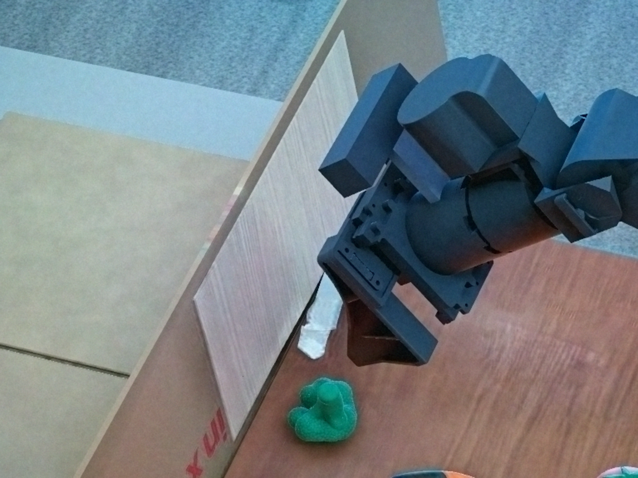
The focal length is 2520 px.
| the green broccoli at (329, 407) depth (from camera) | 1.84 metres |
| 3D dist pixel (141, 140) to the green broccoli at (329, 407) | 0.39 metres |
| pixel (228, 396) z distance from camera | 1.85 metres |
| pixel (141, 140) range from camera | 2.13 metres |
